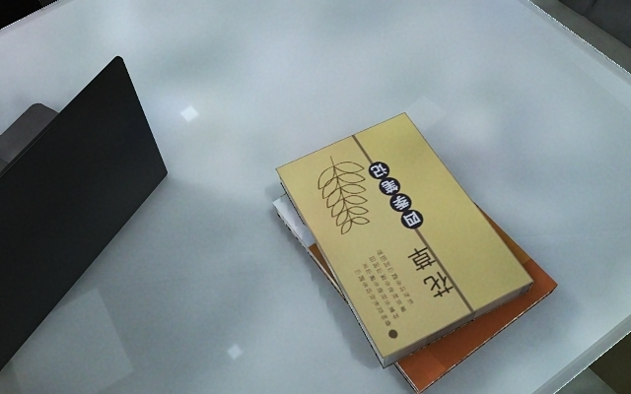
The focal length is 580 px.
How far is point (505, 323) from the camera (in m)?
0.483
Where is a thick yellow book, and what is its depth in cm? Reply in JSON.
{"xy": [383, 204], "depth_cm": 51.9}
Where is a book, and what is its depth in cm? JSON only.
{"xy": [429, 364], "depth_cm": 47.4}
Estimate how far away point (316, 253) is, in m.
0.533
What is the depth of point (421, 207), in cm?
51.5
